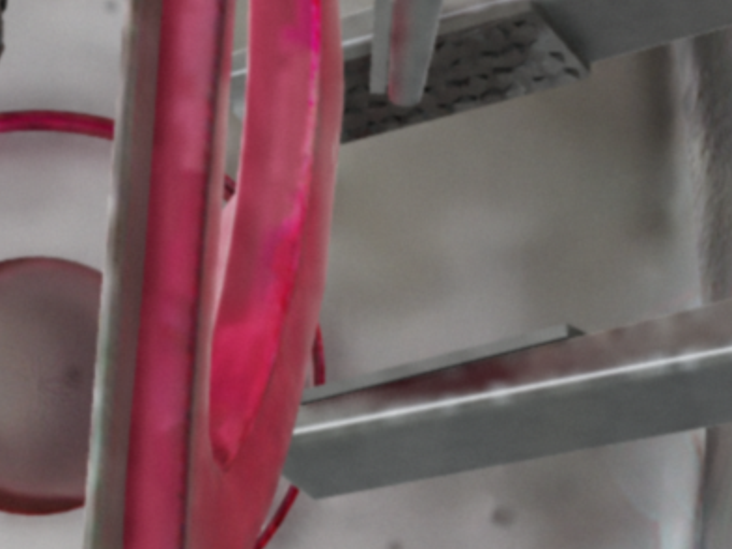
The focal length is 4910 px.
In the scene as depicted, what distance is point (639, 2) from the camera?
0.703 meters

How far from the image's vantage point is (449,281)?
109.2cm

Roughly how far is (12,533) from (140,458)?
0.478 meters

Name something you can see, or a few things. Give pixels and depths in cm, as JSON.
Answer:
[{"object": "red utensil", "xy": [230, 408], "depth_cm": 62.6}]

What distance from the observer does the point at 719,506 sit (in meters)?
1.054

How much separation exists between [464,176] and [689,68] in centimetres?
5.6

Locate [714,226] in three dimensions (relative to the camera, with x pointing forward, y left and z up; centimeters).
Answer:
(107.9, -7.7, 1.0)

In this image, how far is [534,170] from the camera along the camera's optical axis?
1.101 metres

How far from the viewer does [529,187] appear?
3.608 feet

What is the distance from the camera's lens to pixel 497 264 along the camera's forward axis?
1.093 metres

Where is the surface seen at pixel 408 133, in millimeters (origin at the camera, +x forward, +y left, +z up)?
(1104, -9, 32)

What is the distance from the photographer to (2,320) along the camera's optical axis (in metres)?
1.084

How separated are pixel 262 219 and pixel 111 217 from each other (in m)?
0.053

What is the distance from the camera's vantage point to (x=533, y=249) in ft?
3.592
